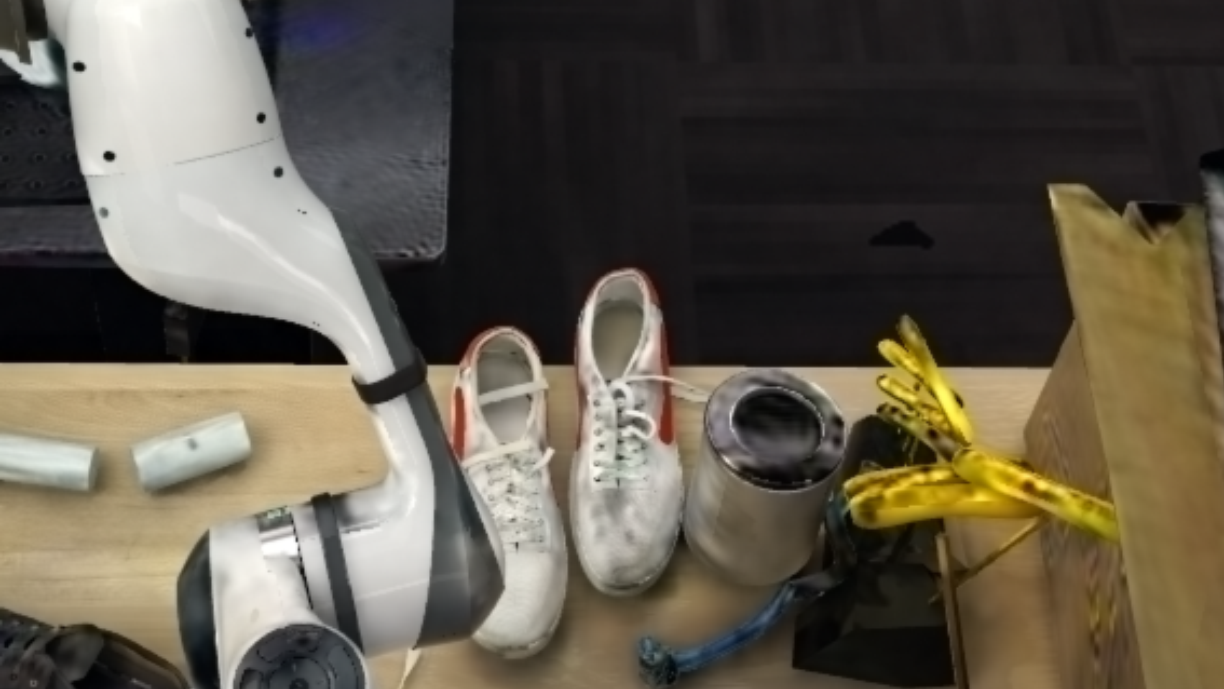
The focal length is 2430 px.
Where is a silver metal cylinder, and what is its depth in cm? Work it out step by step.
Location: (786, 458)
Edges: (697, 455), (828, 499)
Span in pixels = sqrt((828 - 697)^2 + (499 - 455)^2) = 138 px
True span ≈ 9.5 cm
Depth = focal length * true span / span in pixels = 2430 * 9.5 / 138 = 167.3 cm
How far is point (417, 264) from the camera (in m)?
1.901
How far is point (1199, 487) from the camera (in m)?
1.478
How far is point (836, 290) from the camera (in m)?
2.924
